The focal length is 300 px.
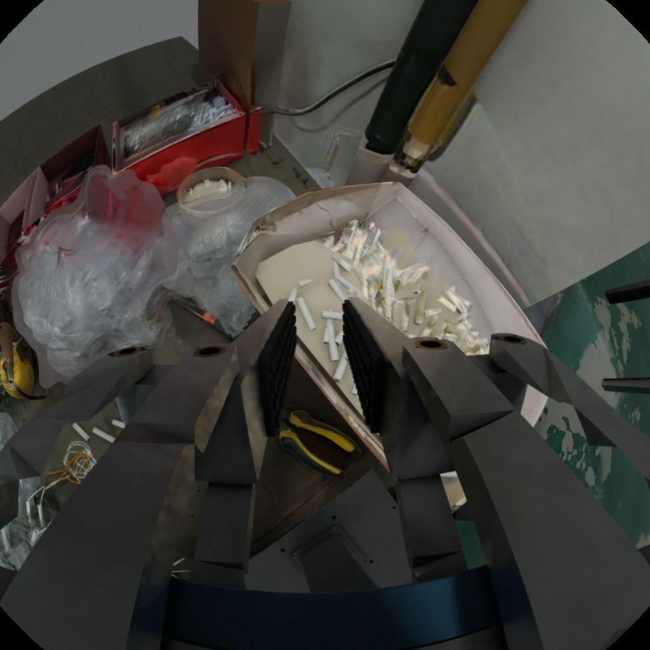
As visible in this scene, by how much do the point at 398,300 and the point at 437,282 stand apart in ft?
0.167

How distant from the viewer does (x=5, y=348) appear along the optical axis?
0.191 m

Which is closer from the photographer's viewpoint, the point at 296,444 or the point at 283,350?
the point at 283,350

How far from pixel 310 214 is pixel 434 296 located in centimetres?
14.9

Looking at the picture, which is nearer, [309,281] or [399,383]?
[399,383]

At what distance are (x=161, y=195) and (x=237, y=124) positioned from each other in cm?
17.9

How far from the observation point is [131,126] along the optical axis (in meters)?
0.366

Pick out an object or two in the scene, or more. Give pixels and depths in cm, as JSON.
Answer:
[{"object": "yellow black pliers", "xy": [299, 416], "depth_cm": 36.2}]

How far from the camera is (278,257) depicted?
0.852ft

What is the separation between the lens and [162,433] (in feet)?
0.086

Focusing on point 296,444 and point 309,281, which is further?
point 296,444

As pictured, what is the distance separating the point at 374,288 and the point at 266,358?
0.227 m

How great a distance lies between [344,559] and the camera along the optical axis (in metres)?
0.568

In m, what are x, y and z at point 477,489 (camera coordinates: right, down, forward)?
(0.012, 0.013, 0.019)

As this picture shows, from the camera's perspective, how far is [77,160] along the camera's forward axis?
0.374m

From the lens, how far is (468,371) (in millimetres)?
38

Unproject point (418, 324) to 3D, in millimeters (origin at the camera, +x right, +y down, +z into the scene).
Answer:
(93, -1, 284)

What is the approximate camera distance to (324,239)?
11.25 inches
